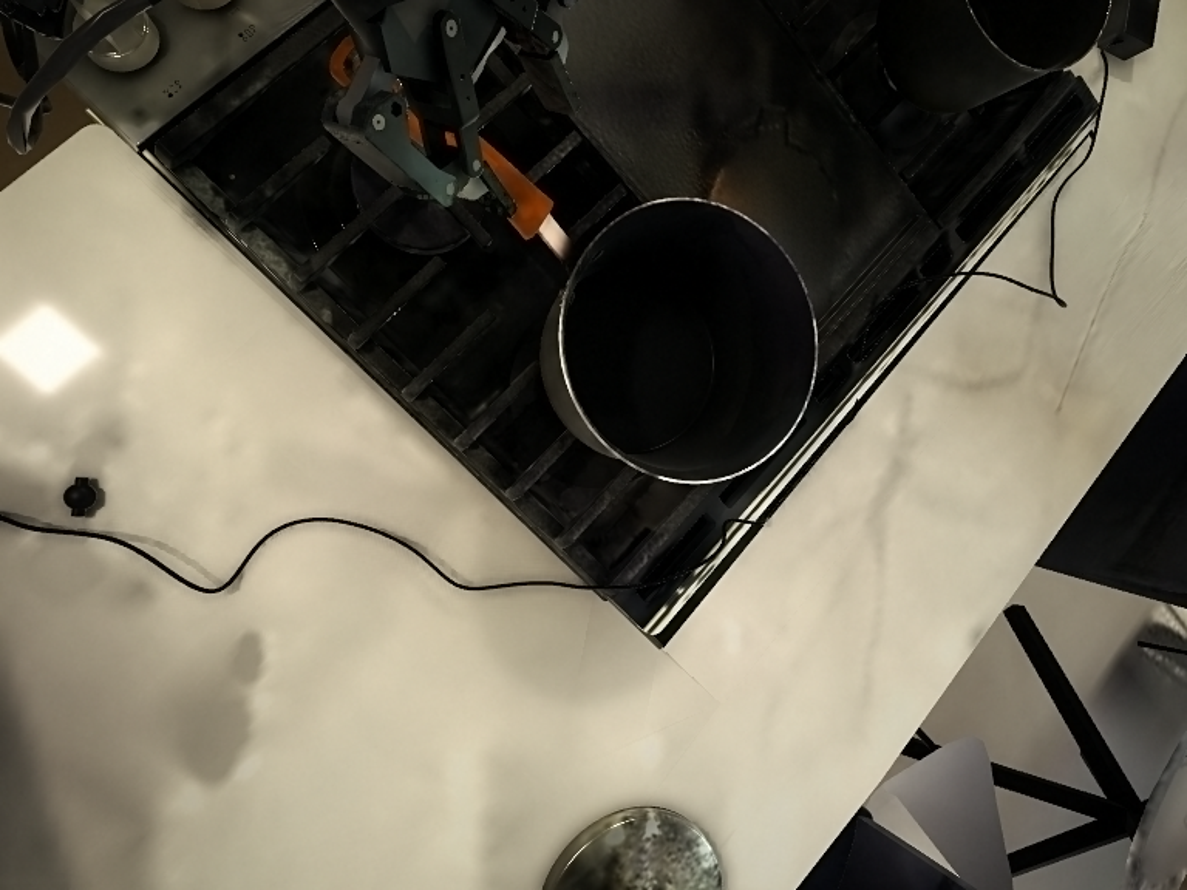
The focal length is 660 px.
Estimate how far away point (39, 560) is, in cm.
47.0
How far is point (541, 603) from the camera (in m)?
0.58
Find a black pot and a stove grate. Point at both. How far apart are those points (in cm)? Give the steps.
Black pot: pixel (674, 370), depth ≈ 57.6 cm
Stove grate: pixel (178, 159), depth ≈ 47.2 cm
Gap across the image ≈ 39.6 cm
Depth gap = 57.6 - 47.2 = 10.4 cm
Total distance = √(gap across the image² + depth gap²) = √(39.6² + 10.4²) = 40.9 cm
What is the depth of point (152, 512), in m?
0.49
